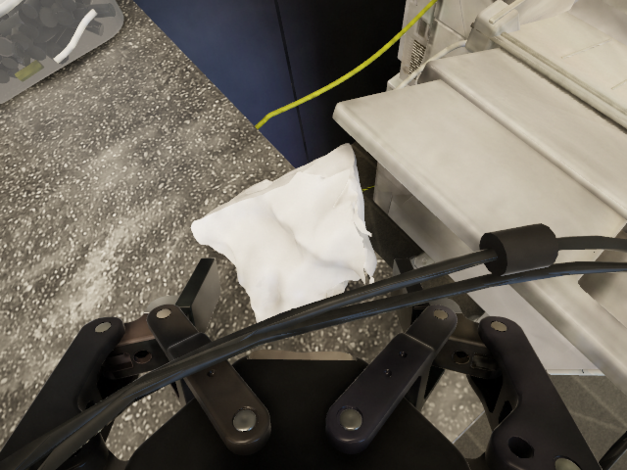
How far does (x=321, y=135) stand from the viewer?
43.38 inches

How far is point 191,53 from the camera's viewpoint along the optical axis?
624mm

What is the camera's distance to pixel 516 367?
0.11 metres

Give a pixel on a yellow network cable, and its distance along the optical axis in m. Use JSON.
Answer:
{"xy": [387, 47], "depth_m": 0.434}

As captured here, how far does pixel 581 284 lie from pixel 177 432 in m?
0.17

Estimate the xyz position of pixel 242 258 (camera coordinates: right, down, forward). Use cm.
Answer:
(-4.0, 1.3, 19.9)

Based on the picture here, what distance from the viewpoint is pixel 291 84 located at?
2.782 ft

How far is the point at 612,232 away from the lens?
0.581ft

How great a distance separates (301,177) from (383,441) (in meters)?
0.13

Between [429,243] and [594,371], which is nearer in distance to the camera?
[594,371]

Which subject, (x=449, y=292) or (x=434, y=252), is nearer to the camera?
(x=449, y=292)

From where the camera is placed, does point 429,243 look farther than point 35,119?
Yes

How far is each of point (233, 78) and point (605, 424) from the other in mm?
1213

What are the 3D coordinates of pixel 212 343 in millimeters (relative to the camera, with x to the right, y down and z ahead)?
(-26, 27, 90)

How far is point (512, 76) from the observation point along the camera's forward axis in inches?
10.08

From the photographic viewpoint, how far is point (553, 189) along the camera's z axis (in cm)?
18.6

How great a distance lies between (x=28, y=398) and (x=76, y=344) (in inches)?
5.91

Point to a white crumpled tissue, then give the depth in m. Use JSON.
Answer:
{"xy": [286, 257], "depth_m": 0.188}

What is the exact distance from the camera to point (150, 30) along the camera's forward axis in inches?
12.49
